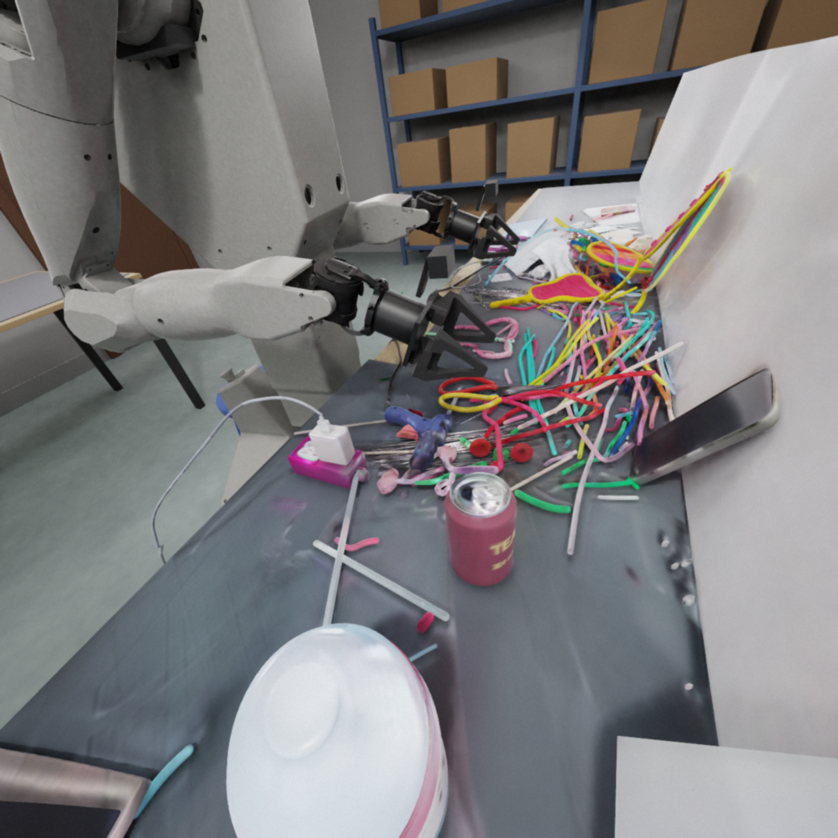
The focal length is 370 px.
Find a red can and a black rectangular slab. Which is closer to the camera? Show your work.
Red can: pixel (472, 509), depth ~ 31.9 cm
Black rectangular slab: pixel (731, 418), depth ~ 35.8 cm
Comparison: 31.9 < 35.8
Closer: red can
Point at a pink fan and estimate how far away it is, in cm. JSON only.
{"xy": [573, 283], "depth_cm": 90.2}
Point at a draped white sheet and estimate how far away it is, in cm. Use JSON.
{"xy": [552, 253], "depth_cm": 99.5}
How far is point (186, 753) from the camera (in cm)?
29.6
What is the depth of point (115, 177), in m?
0.502
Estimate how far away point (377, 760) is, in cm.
12.7
